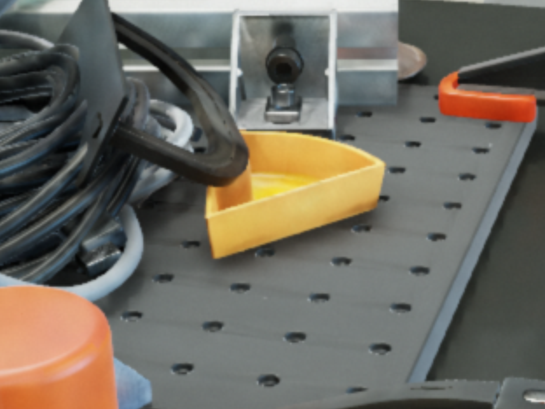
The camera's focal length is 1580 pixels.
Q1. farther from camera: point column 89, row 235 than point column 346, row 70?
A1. no

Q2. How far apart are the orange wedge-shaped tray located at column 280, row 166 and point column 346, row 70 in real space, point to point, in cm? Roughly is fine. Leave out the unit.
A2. 8

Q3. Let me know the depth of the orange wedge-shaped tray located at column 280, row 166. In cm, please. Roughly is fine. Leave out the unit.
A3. 55

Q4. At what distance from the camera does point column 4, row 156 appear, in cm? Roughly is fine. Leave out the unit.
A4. 49

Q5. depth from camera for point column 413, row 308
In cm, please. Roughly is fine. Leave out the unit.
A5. 47

